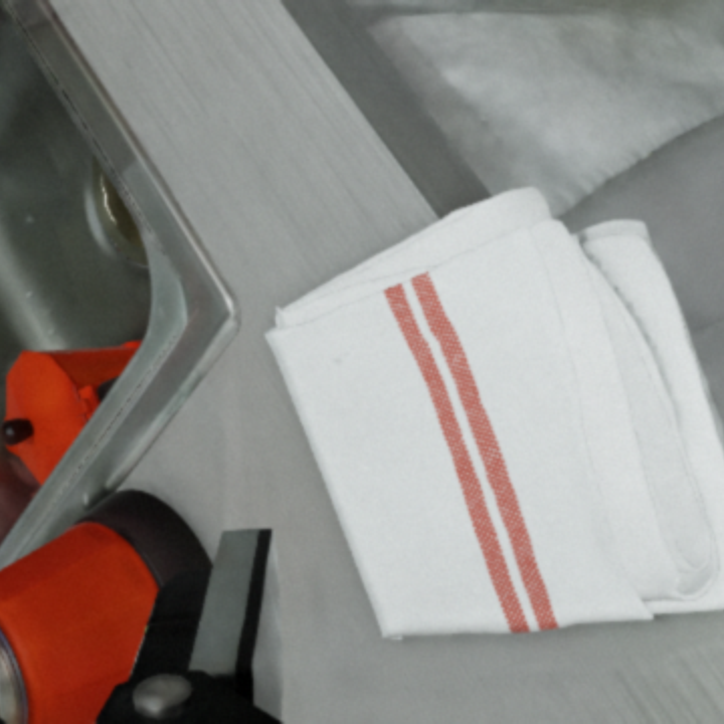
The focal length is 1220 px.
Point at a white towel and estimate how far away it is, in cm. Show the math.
Pixel: (588, 403)
Opposite edges: (436, 223), (586, 623)
Size in pixels = √((586 - 436)² + (623 - 223)²) = 427 px
Actual size ≈ 15.6 cm
Distance = focal length × actual size / size in pixels = 1220 × 15.6 / 427 = 44.6 cm
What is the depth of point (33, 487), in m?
0.913
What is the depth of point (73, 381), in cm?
83.4
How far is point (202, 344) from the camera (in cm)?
57.5
